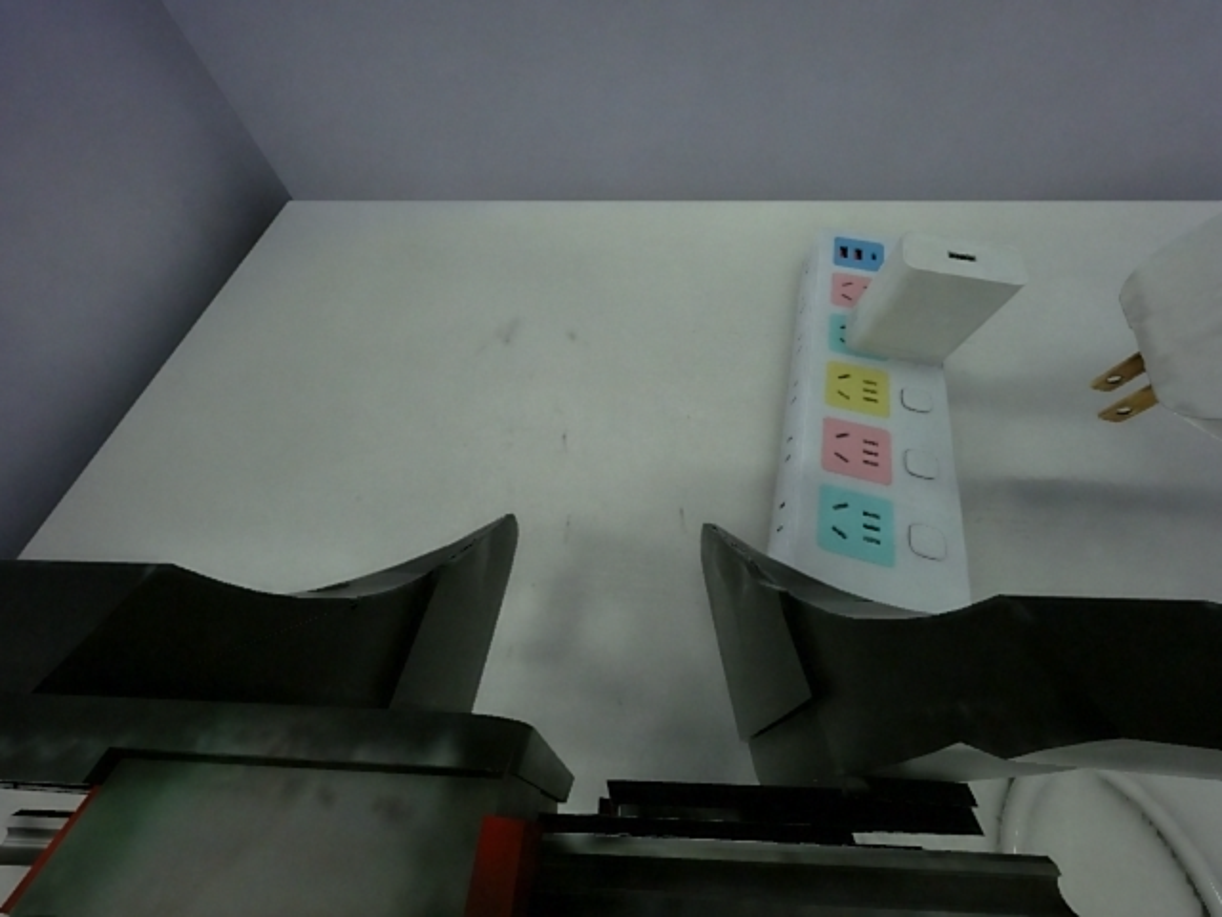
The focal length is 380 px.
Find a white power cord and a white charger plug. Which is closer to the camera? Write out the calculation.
White power cord: pixel (1194, 858), depth ≈ 14.2 cm
White charger plug: pixel (938, 281), depth ≈ 18.4 cm
Depths: 14.2 < 18.4
Answer: white power cord
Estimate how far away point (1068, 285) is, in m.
0.299
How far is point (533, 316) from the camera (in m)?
0.296
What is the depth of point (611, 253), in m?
0.330
